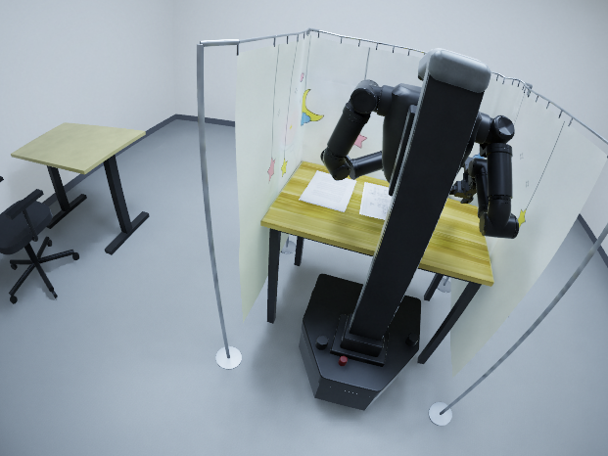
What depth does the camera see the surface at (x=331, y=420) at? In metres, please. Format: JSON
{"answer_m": 1.34}
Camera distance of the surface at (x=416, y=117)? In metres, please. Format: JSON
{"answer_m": 0.74}
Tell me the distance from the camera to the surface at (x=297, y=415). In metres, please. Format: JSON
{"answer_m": 1.35}
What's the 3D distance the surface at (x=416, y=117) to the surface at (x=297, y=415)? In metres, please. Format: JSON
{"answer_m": 1.36}
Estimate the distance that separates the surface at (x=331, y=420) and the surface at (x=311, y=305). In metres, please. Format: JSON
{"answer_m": 0.58}
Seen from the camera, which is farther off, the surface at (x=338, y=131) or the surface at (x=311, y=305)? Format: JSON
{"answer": "surface at (x=311, y=305)"}
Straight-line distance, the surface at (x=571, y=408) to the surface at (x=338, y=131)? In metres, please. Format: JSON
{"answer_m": 2.19}
